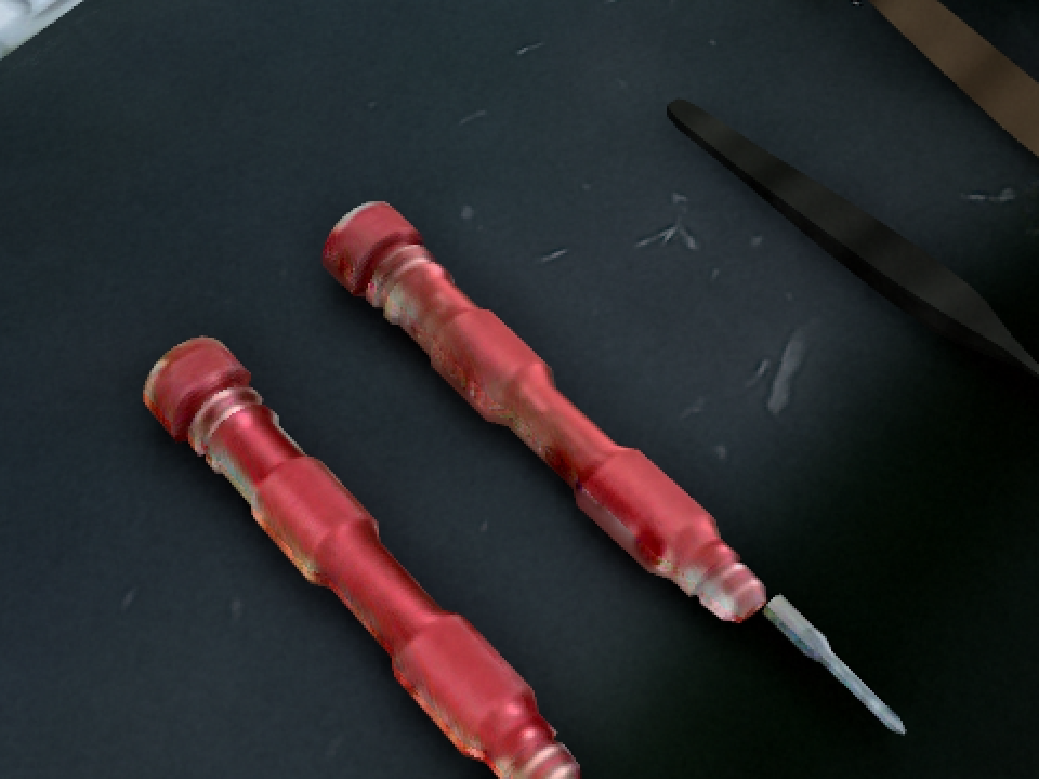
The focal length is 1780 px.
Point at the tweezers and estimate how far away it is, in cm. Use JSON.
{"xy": [836, 232], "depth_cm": 29.2}
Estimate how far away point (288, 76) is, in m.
0.337
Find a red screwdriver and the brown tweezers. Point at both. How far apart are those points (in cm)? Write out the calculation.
Red screwdriver: pixel (364, 236), depth ~ 29.2 cm
Brown tweezers: pixel (1003, 87), depth ~ 30.8 cm
Offset in the image plane ~ 11.3 cm
Depth offset = 30.8 - 29.2 = 1.6 cm
Distance = sqrt(offset in the image plane**2 + depth offset**2) = sqrt(11.3**2 + 1.6**2) = 11.4 cm
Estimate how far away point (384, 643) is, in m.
0.256
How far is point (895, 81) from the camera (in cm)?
31.7
